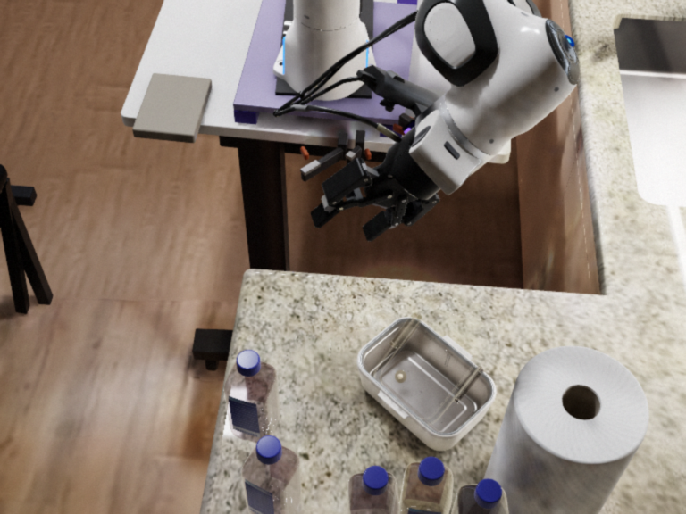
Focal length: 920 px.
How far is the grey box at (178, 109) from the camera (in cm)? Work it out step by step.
Actual size ≈ 11.4 cm
Endpoints: (143, 99), (202, 117)
Size in pixels = sqrt((202 - 143)^2 + (117 - 99)^2) = 62 px
Distance = focal length * actual size / size in pixels = 920 * 11.4 / 62 = 169.2 cm
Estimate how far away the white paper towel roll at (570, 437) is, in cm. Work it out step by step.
Actual size ≈ 14.4 cm
Endpoints: (504, 415), (632, 458)
Size in pixels = sqrt((632 - 504)^2 + (458 - 415)^2) = 135 px
Distance = focal length * actual size / size in pixels = 920 * 14.4 / 135 = 98.1 cm
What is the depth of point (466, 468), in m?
1.263
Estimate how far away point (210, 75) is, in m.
1.723
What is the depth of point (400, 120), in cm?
158.6
